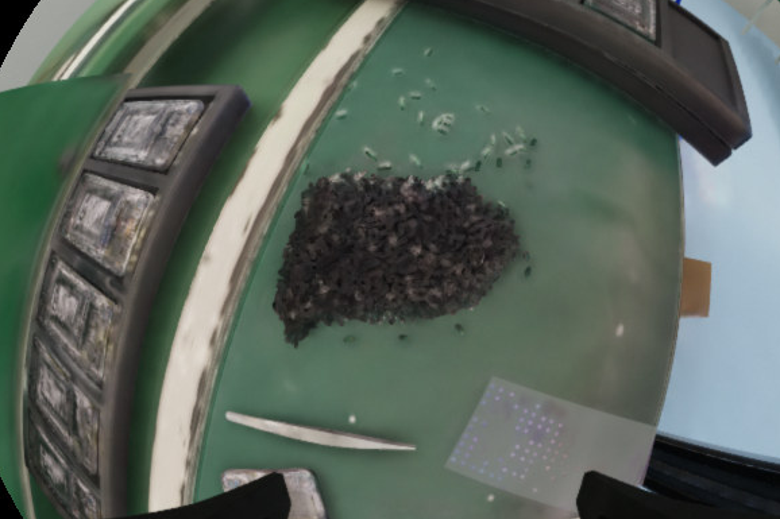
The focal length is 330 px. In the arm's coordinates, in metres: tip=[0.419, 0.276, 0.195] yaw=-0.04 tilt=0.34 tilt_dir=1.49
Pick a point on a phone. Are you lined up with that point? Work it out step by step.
Phone: at (91, 223)
Spot straight below the gripper: (428, 423)
Offset right in the picture ~ -0.325 m
Offset up in the picture ~ 0.135 m
Picture right, in the arm's axes = (cos(yaw), sin(yaw)) = (cos(-0.04), sin(-0.04)) = (0.999, -0.040)
Picture up, in the arm's axes = (-sin(yaw), cos(yaw)) = (0.040, 0.999)
Move = offset right * picture right + offset up * picture up = -0.325 * (0.999, -0.040) + 0.135 * (0.040, 0.999) = (-0.319, 0.148) m
New position = tip + move = (0.419, 0.276) + (-0.319, 0.148) = (0.100, 0.424) m
Length of the move = sqrt((-0.319)**2 + 0.148**2) = 0.352 m
Lined up (within 0.02 m)? 0.352 >= 0.02, so no
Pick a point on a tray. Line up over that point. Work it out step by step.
Tray: at (130, 317)
Spot straight below the gripper: (428, 423)
Offset right in the picture ~ -0.236 m
Offset up in the picture ~ 0.053 m
Picture right, in the arm's axes = (cos(yaw), sin(yaw)) = (cos(-0.04), sin(-0.04)) = (0.999, -0.040)
Picture up, in the arm's axes = (-sin(yaw), cos(yaw)) = (0.040, 0.999)
Move = offset right * picture right + offset up * picture up = -0.236 * (0.999, -0.040) + 0.053 * (0.040, 0.999) = (-0.234, 0.062) m
New position = tip + move = (0.419, 0.276) + (-0.234, 0.062) = (0.185, 0.338) m
Length of the move = sqrt((-0.234)**2 + 0.062**2) = 0.242 m
Lined up before the move (within 0.02 m)? 0.242 >= 0.02, so no
